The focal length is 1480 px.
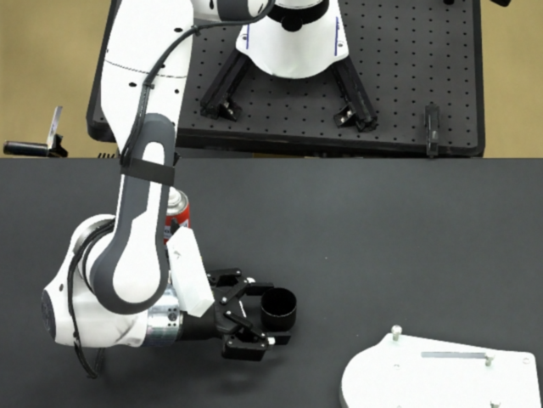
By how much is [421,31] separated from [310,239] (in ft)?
1.71

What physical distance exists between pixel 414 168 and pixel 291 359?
426 millimetres

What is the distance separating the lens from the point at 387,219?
2.30 m

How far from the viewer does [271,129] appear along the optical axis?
242.1cm

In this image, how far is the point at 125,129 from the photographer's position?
1.90m

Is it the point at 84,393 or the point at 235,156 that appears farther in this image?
the point at 235,156

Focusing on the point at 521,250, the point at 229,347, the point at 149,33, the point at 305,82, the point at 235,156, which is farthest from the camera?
the point at 235,156

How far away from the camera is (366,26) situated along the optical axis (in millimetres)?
2597

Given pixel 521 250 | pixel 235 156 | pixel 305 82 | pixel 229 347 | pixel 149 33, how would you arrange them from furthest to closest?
1. pixel 235 156
2. pixel 305 82
3. pixel 521 250
4. pixel 229 347
5. pixel 149 33

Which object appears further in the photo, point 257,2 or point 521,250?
point 521,250

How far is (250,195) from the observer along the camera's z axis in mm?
2329

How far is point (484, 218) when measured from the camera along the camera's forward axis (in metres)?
2.31

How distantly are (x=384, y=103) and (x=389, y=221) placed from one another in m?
0.26

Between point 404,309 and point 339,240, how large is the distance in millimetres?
160

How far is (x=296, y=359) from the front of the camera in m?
2.12

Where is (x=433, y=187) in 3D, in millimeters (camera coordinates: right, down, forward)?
(256, -26, 2347)

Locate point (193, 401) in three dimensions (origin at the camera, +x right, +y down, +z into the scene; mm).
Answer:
(-110, 276, 2072)

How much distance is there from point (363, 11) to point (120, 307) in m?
0.93

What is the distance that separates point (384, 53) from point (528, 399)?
2.432 feet

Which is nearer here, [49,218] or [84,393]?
[84,393]

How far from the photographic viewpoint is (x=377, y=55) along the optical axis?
254.8 cm

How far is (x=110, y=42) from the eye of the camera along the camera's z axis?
1.93m

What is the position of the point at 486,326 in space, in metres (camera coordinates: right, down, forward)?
(0.315, 0.180, 2.166)
